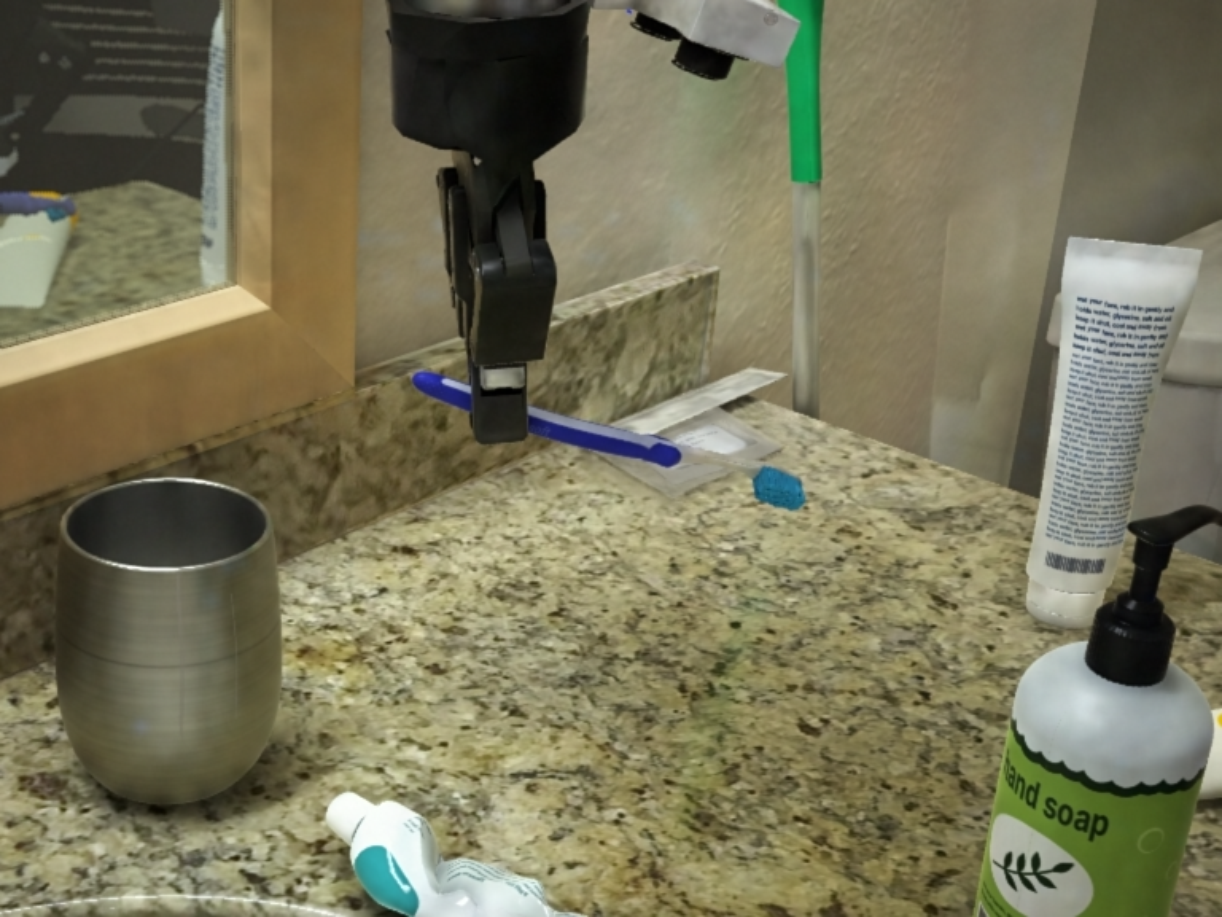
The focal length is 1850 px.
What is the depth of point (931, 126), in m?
1.351
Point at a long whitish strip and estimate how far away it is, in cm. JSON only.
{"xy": [723, 395], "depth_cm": 113.8}
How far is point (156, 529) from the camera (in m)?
0.750
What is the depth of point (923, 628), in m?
0.905
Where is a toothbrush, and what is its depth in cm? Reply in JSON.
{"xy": [635, 446], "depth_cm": 76.2}
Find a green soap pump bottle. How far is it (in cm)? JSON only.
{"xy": [1073, 755], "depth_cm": 61.0}
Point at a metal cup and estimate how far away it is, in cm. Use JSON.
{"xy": [132, 707], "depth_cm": 69.1}
